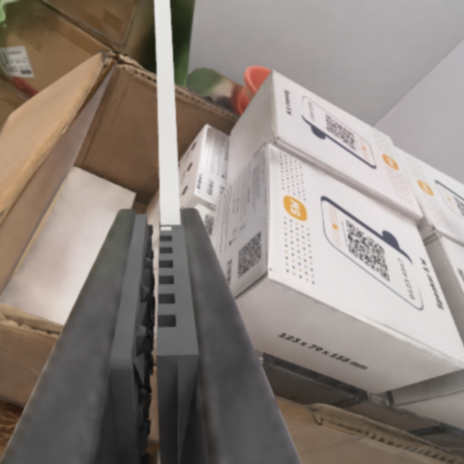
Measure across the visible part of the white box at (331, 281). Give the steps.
Actual size: about 19.5 cm
Opposite edges: (280, 150), (376, 394)
Size in the image = sqrt((376 - 280)^2 + (394 - 150)^2) = 262 px
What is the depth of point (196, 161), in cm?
38.1
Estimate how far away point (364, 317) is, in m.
0.21
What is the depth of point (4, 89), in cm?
71.8
